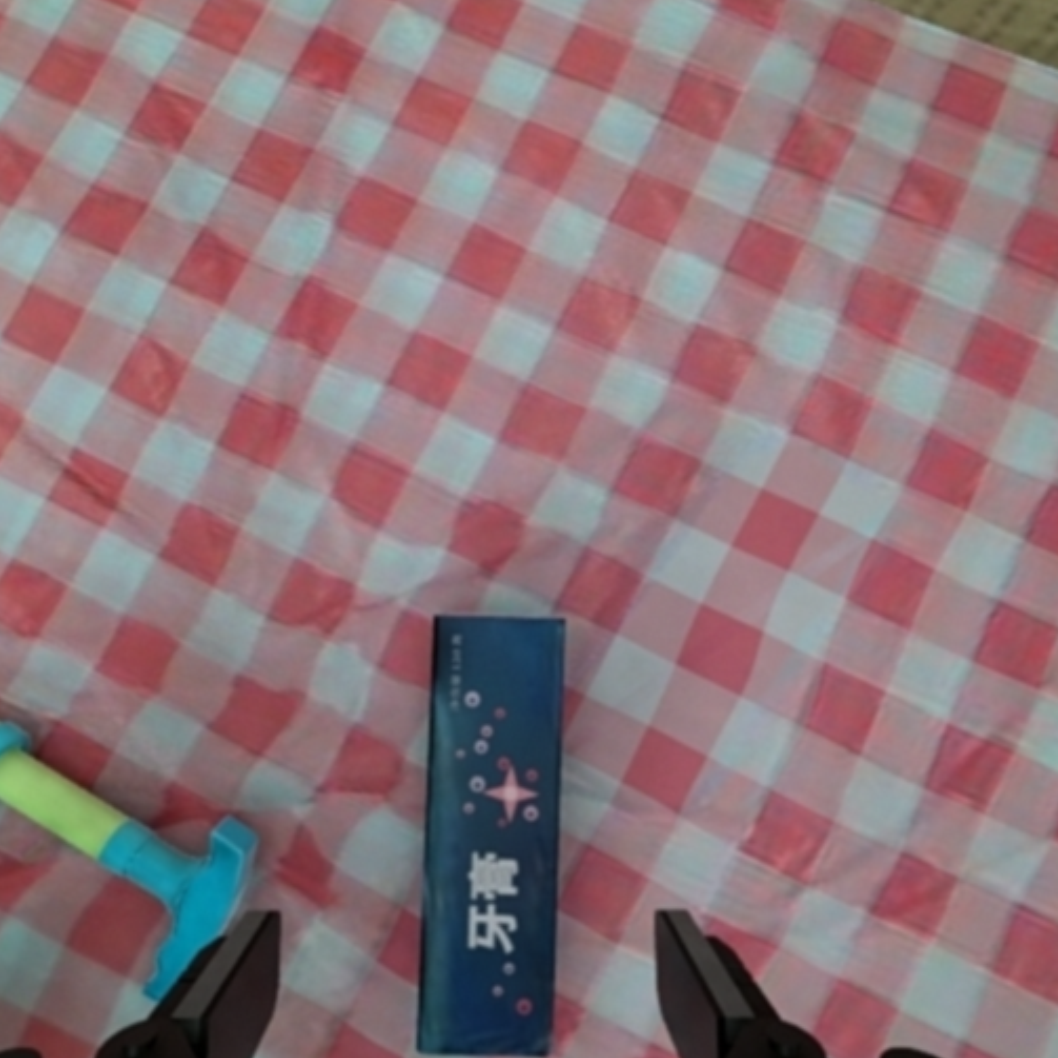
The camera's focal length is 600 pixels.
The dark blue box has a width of 5 cm.
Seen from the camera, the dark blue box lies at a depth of 23 cm.
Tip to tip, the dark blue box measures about 16 cm.
